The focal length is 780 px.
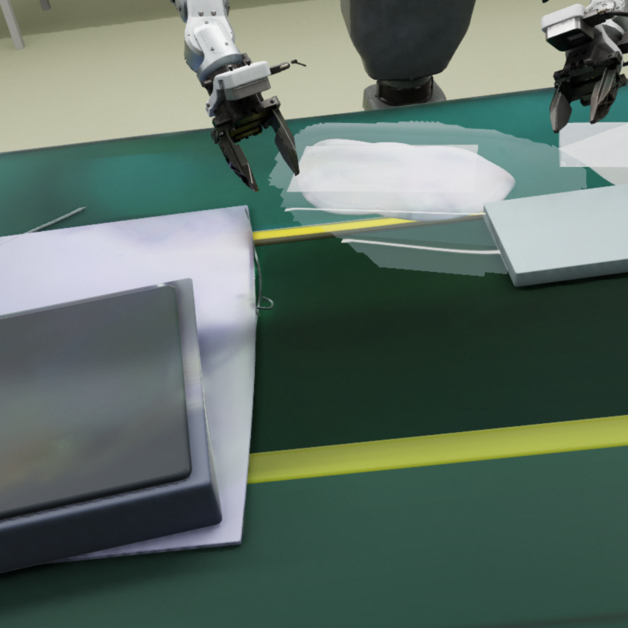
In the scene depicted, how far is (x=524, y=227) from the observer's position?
2.960 ft

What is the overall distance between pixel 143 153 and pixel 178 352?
0.561 metres

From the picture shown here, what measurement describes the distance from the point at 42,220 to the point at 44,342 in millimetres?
362

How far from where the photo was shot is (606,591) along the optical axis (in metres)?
0.575

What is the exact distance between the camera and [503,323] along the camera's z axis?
81.3cm

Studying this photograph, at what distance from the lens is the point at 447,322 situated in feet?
2.701

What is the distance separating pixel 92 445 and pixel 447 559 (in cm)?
30.0

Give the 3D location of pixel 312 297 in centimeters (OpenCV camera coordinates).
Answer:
(-0.2, -1.9, 87.9)

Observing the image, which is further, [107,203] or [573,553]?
[107,203]

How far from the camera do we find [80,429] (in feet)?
2.167

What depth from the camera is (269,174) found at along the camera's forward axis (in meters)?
1.097

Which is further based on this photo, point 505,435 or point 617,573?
point 505,435

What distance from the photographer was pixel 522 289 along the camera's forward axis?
2.798ft

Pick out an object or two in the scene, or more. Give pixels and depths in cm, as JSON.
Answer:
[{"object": "white box", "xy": [541, 245], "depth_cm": 87.4}, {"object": "translucent plastic bag", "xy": [614, 138], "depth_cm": 106.0}]

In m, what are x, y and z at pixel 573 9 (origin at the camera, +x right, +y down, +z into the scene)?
(0.287, -0.336, 0.854)

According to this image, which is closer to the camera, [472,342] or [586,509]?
[586,509]

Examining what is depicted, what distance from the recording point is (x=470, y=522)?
630 millimetres

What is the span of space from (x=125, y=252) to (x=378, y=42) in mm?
509
